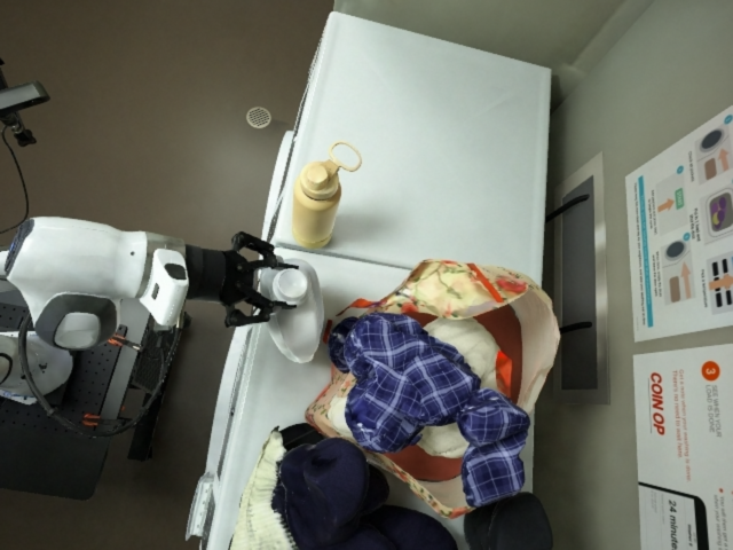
Check whether the distance from the camera to the blue plaid clothing seen at (434, 394) exceeds 420 millimetres. Return a boolean. True
Compare the depth of the point at (84, 399) and the yellow water bottle seen at (312, 230); which is closer to the camera? The yellow water bottle seen at (312, 230)
between the point at (231, 148) and the point at (121, 414) which is further from camera The point at (231, 148)
Which is the closer of the two, the point at (581, 339) or the point at (440, 493)? The point at (440, 493)
